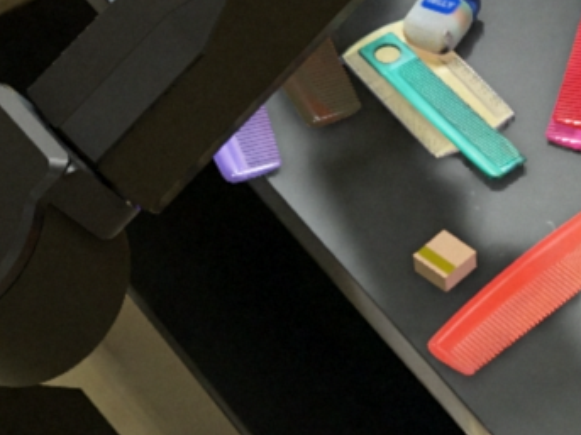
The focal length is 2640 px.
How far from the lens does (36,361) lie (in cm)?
142.3

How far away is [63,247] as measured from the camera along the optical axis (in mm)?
1390

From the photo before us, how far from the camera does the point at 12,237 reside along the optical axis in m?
1.361

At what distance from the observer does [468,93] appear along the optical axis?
169.1cm

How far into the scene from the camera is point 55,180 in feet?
4.485

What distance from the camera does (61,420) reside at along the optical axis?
7.490 ft

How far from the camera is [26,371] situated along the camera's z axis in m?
1.431

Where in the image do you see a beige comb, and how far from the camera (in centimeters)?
(471,87), 169.5 centimeters
